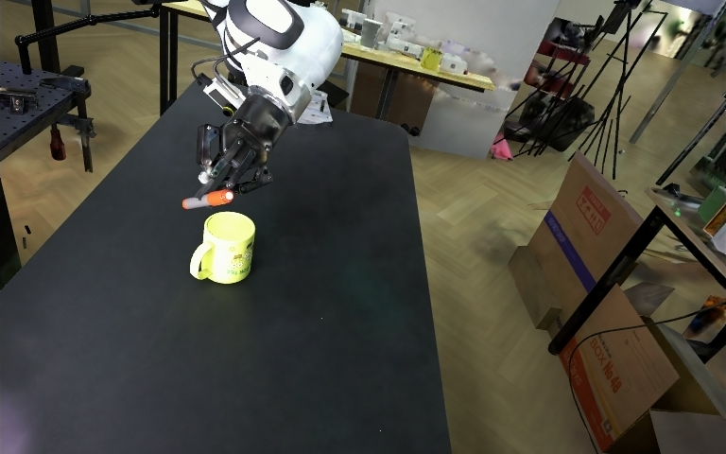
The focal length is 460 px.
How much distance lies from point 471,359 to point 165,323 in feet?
4.422

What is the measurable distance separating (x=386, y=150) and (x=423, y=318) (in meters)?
0.655

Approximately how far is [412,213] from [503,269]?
1328 mm

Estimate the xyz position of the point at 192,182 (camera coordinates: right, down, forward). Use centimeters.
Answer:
(-37.5, -9.9, 102.2)

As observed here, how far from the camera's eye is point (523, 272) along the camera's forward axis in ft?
7.151

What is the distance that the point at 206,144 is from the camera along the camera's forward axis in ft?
2.141

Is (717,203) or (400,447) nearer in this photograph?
(400,447)

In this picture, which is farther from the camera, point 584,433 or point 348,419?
point 584,433

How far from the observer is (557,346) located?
6.208 feet

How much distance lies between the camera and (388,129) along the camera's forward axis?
1.517 meters

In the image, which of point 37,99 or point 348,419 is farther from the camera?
point 37,99

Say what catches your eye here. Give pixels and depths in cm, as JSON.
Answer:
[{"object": "lime green mug", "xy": [230, 262], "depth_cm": 78.4}]

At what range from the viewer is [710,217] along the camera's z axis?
1.400 meters

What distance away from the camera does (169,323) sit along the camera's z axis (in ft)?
2.363

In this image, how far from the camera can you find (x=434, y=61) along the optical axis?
229.1 centimetres

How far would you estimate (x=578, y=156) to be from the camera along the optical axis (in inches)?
79.01

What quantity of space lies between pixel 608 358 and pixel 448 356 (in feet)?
1.837

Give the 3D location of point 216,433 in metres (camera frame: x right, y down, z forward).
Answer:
(-0.190, 0.269, 0.605)
